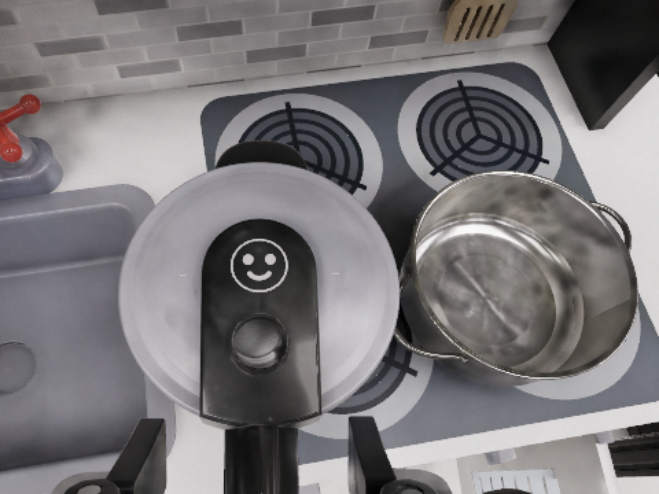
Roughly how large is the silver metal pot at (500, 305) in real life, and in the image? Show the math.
True span ≈ 12.0 cm
Edges: (409, 248), (635, 317)
Span in pixels = √((635 − 409)² + (317 − 248)²) = 236 px
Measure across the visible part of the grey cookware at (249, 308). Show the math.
True span ≈ 12.9 cm
Edges: (187, 410), (330, 179)
Span in pixels = √((330 − 187)² + (410 − 179)²) = 272 px
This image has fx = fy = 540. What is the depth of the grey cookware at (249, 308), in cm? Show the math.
Depth = focal length × true span / span in pixels = 540 × 12.9 / 272 = 25.6 cm
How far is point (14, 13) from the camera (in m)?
0.325
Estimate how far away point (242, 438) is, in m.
0.219
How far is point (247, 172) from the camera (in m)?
0.277
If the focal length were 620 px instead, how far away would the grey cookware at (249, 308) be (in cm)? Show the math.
Depth = focal length × true span / span in pixels = 620 × 12.9 / 272 = 29.4 cm
